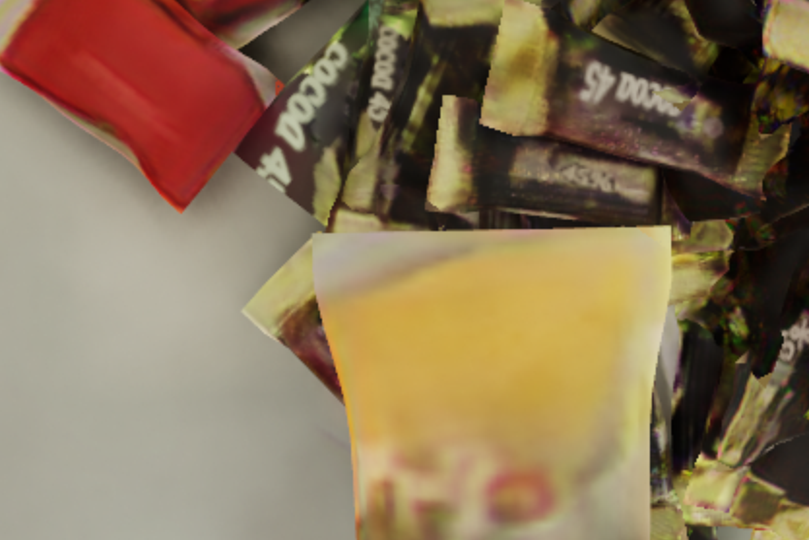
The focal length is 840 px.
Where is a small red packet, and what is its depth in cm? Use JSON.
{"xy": [84, 37], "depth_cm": 18.4}
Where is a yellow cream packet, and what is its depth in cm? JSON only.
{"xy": [495, 523], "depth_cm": 9.3}
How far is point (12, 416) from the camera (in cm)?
19.7
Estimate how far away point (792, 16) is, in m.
0.16
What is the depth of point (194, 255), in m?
0.20
